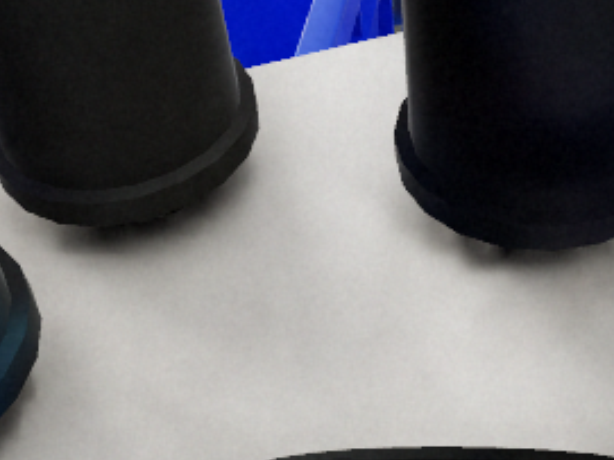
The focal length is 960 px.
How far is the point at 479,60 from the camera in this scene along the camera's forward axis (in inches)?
4.84

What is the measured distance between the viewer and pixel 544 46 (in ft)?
0.386

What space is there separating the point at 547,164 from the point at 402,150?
27 mm

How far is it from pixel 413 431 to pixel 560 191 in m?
0.039

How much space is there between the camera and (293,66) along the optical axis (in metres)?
0.192

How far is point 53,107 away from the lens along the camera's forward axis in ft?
0.465

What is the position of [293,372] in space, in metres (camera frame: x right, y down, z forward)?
(-0.002, 0.021, 0.138)

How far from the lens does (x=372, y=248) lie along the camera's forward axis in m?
0.154

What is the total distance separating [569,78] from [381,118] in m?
0.060

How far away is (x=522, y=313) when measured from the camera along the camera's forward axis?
0.140m

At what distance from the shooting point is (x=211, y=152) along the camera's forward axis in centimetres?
15.6

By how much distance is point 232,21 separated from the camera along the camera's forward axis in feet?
2.139

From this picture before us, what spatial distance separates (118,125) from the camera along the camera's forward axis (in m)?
0.145

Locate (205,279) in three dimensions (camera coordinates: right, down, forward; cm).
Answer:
(-1.6, 0.8, 15.3)

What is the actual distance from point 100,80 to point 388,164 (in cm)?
5.3

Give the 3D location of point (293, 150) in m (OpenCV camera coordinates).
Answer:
(-0.002, -0.014, 0.173)

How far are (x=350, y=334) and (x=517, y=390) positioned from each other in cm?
2.6
